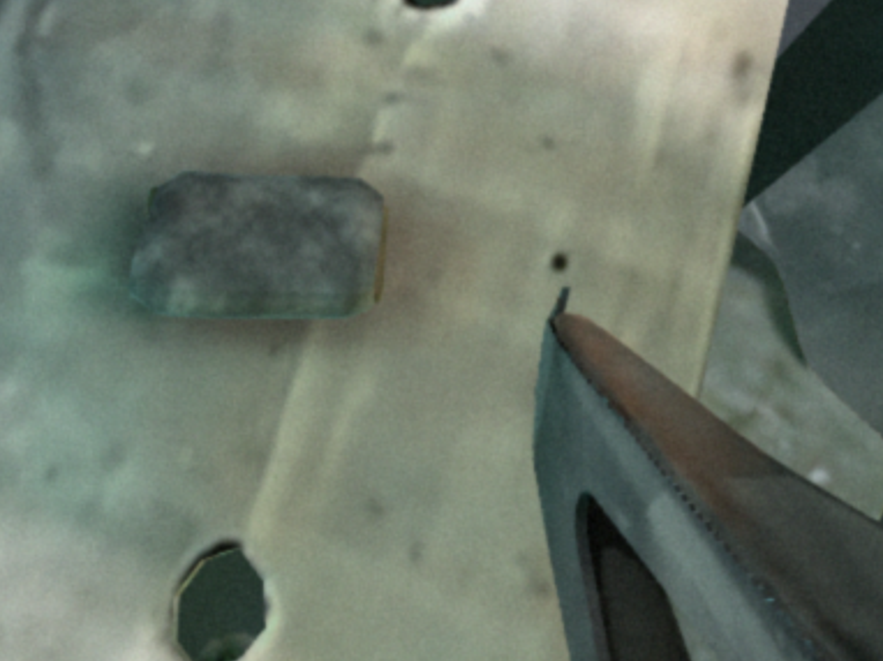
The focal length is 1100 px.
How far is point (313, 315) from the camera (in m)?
0.167
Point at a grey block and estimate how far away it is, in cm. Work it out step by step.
Position in the image: (285, 262)
Edge pixels: (139, 242), (385, 251)
Apparent span = √((385 − 139)² + (251 − 242)²) = 246 px
Real span ≈ 3.7 cm
Depth = focal length × real span ÷ apparent span = 1100 × 3.7 ÷ 246 = 16.5 cm
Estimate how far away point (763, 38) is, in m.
0.188
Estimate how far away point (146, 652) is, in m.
0.164
